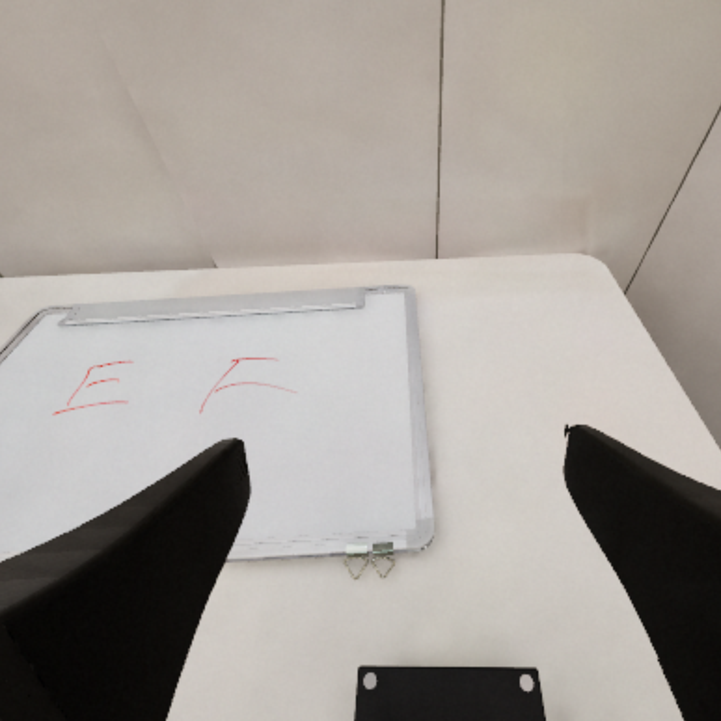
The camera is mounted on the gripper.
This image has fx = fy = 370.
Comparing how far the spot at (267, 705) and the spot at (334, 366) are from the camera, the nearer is the spot at (267, 705).
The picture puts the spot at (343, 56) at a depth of 48 centimetres.
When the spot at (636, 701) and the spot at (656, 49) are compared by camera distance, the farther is the spot at (656, 49).
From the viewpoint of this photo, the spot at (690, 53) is 43 centimetres away.
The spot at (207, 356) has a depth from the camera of 55 centimetres.
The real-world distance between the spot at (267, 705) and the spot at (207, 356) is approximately 39 centimetres.
